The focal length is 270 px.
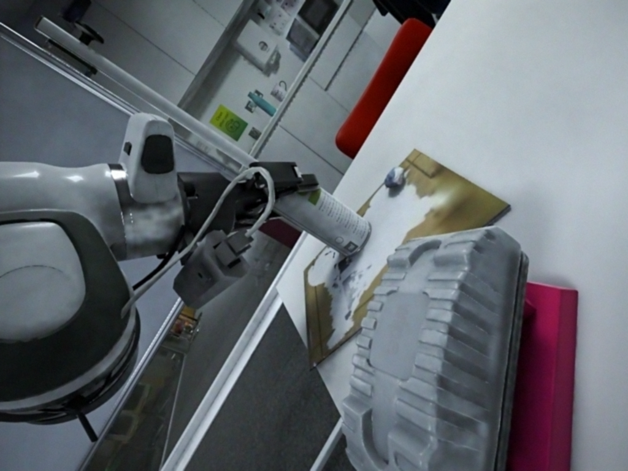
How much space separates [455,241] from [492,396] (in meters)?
0.07

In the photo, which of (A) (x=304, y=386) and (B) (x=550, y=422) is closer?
(B) (x=550, y=422)

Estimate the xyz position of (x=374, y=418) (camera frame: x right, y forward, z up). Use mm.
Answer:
(29, 128, -87)

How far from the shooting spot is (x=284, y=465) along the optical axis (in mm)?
1355

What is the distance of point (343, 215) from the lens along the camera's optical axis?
0.37 meters

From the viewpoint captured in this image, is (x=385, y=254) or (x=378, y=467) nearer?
(x=378, y=467)

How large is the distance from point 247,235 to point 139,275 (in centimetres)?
60.2

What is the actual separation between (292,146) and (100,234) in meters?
2.07

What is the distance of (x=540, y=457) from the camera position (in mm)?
134

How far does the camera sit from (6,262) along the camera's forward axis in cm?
14.5

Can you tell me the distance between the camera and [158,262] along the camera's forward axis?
25.80 inches

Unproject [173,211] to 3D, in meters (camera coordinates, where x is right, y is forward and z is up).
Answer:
(-0.123, 0.236, 0.021)

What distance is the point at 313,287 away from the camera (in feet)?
1.49

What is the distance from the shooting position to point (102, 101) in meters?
0.58

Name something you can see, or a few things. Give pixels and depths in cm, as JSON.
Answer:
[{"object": "grey whiteboard eraser", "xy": [422, 373], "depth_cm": 11.2}]

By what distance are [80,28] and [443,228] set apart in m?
0.78

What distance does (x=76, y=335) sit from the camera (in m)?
0.15
